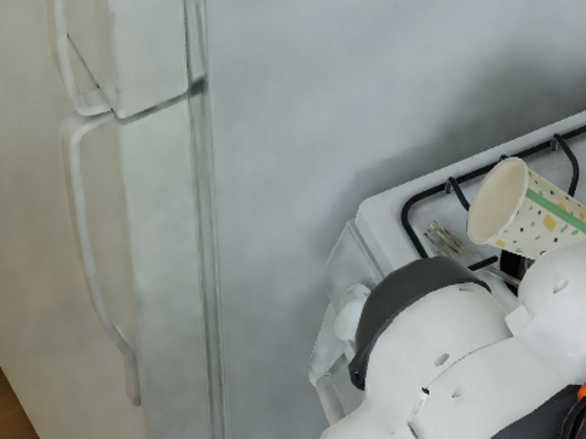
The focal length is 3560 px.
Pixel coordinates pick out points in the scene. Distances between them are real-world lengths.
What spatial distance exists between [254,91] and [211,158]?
9.4cm

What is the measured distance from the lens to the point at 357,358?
2.641 metres

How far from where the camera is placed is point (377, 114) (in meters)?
3.431

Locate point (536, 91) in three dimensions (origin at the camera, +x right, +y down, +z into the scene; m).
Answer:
(0.242, -0.127, 3.540)

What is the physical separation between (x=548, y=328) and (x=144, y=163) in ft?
2.618

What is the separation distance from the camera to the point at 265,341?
3.665 metres

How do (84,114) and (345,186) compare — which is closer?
(84,114)

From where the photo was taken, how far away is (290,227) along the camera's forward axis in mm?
3515

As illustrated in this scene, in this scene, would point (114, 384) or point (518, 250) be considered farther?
point (114, 384)

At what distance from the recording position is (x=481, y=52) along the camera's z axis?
3434 mm

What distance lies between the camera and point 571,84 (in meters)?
3.561

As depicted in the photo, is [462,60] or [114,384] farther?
[114,384]

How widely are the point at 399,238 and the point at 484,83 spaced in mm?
179

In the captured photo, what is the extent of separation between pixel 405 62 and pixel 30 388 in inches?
41.30

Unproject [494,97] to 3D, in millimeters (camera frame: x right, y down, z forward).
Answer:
(198, -120, 3510)

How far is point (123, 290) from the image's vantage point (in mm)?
3519

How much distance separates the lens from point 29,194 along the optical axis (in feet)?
12.398
